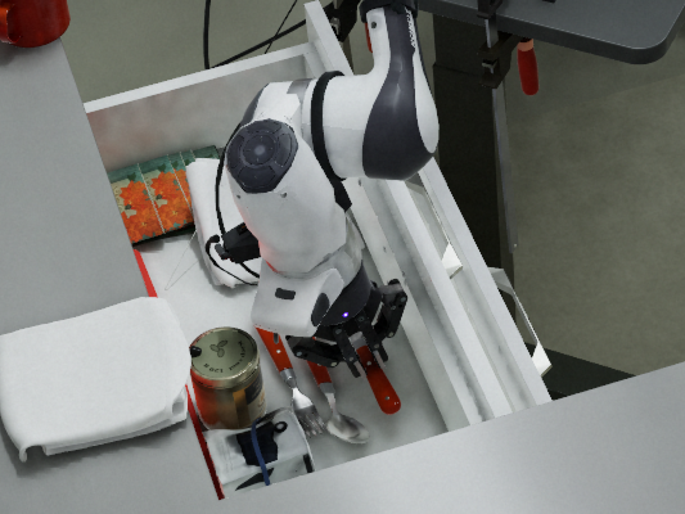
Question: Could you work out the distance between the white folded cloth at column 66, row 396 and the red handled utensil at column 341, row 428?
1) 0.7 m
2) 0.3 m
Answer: 2)

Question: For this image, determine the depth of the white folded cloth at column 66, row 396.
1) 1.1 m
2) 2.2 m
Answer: 2)

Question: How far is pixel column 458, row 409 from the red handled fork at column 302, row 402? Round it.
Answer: 0.2 m.

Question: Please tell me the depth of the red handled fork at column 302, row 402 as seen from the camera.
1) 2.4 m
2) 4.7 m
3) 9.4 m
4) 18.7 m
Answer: 1)

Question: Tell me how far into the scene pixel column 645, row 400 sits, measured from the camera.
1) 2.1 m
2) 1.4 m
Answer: 1)

